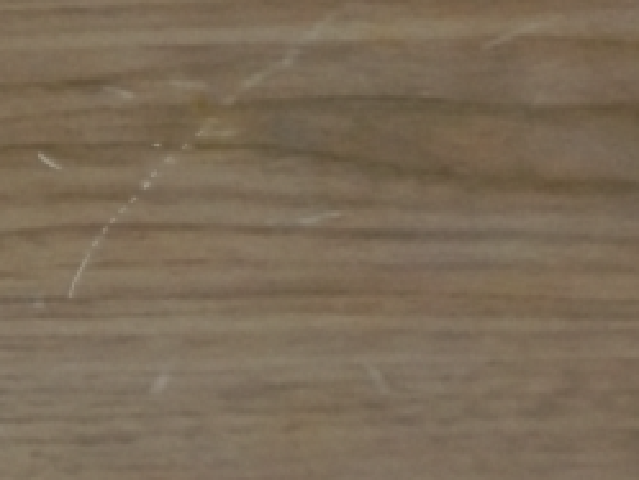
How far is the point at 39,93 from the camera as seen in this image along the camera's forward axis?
0.300m

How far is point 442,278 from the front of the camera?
10.86 inches

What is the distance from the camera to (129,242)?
282mm

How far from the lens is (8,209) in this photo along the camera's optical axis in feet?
0.939

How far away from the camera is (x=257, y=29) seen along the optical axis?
12.09 inches

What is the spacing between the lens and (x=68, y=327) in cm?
27.3

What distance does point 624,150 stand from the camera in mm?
290

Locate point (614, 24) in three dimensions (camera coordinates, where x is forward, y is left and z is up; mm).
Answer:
(305, -62, 45)

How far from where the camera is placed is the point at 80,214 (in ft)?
0.936

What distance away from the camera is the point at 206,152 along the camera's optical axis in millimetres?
292

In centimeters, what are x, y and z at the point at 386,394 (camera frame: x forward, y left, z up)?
(26.4, -1.2, -2.9)

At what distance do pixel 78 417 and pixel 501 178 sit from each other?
0.315 ft

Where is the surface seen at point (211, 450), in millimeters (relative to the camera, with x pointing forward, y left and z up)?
(259, 20, -39)

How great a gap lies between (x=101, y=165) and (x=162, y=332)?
4.1cm

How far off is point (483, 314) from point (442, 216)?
2.3cm
